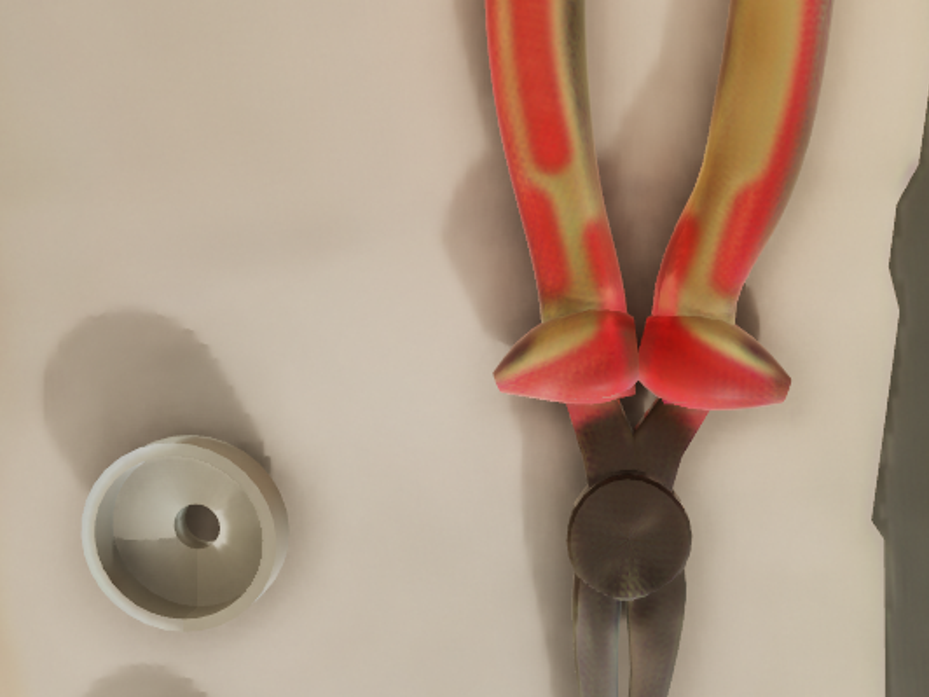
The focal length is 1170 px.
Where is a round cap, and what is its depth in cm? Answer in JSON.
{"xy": [151, 523], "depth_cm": 18.2}
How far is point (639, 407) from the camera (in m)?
0.18
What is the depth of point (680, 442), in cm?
17.2
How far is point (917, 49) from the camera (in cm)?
17.4
